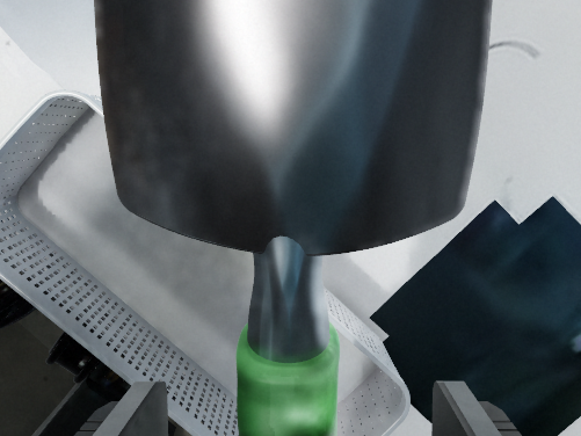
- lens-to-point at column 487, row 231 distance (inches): 13.9
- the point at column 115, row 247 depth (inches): 14.0
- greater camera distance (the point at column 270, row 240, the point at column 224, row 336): point at column 224, row 336
